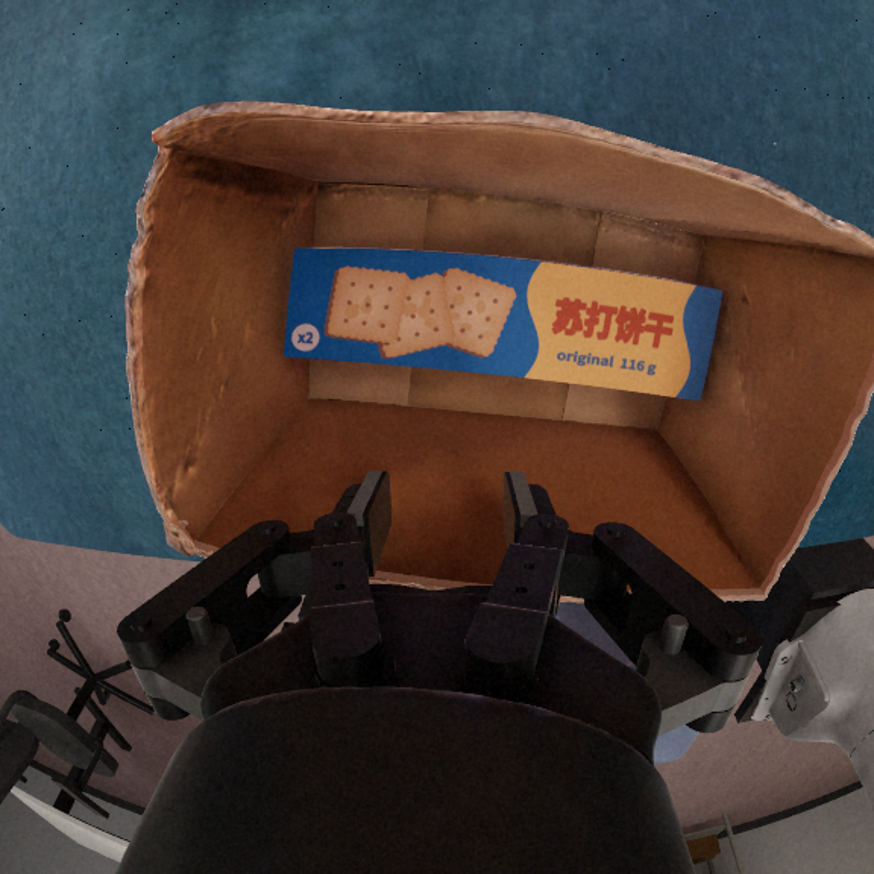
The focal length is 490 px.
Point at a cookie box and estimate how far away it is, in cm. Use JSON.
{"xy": [635, 313], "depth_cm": 22.6}
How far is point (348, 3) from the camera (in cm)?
19.7
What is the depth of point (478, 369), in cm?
24.0
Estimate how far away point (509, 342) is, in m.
0.23
